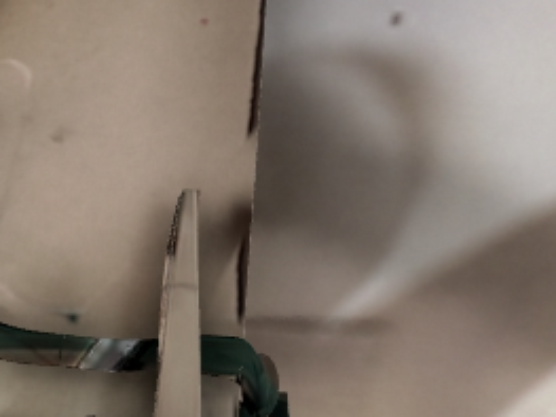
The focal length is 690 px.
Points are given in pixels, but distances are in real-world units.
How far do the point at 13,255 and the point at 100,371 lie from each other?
0.038 meters

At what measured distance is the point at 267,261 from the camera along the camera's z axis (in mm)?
546

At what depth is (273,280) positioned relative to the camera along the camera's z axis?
56.6cm

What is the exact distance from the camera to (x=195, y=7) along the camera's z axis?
22.8 cm

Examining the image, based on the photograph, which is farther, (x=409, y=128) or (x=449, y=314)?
(x=449, y=314)

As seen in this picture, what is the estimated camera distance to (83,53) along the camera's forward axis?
207 mm

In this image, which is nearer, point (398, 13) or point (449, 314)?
point (398, 13)

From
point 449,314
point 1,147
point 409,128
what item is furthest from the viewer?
point 449,314

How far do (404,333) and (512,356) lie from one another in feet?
0.332

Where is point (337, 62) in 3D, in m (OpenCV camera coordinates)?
(0.032, -0.082, 0.399)

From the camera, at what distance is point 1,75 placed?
0.649ft

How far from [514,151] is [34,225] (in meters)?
0.353

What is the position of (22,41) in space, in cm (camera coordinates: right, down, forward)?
(-8.0, -5.2, 20.9)

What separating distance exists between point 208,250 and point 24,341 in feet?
0.156

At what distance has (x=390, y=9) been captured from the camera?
0.373 metres

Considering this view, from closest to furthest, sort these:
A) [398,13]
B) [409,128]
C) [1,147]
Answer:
[1,147], [398,13], [409,128]

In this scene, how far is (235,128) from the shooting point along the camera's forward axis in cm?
19.3

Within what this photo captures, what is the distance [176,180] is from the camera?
7.01 inches

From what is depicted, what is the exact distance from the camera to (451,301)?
0.581m

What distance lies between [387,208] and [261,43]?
29.2cm

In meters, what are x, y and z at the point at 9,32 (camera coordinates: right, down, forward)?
(-0.085, -0.056, 0.211)
